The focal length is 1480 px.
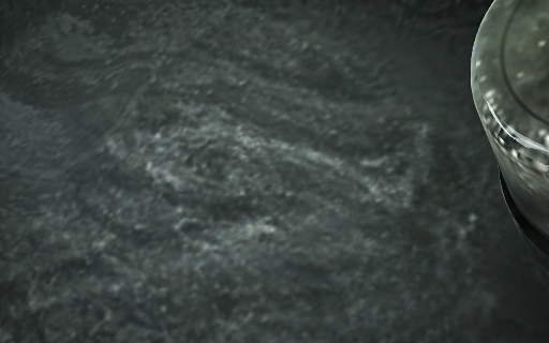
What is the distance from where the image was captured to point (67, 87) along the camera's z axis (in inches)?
27.27

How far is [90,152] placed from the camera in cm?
66.3

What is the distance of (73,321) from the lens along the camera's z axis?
24.15 inches

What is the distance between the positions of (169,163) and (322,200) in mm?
79

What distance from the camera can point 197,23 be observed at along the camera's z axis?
68.2cm

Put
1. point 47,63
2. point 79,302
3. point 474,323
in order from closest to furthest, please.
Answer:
1. point 474,323
2. point 79,302
3. point 47,63

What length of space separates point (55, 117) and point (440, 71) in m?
0.186

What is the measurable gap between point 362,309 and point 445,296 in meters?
0.033

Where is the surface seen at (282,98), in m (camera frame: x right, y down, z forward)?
(0.003, -0.032, 0.636)

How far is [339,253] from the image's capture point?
1.901 feet

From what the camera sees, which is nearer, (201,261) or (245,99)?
(201,261)

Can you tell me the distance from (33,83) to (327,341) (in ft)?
0.735

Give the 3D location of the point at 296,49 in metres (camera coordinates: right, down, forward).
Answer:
(0.010, -0.053, 0.648)

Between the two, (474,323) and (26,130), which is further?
(26,130)

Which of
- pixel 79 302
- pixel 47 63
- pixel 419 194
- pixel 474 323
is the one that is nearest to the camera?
pixel 474 323

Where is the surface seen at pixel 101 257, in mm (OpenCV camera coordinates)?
(-73, 37, 626)

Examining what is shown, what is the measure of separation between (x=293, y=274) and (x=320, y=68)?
102 mm

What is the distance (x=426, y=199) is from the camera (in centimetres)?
57.7

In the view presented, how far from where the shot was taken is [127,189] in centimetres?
64.2

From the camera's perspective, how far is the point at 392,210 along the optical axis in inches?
22.86

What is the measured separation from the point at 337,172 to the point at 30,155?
156 millimetres

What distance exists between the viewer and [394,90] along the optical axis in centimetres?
61.4
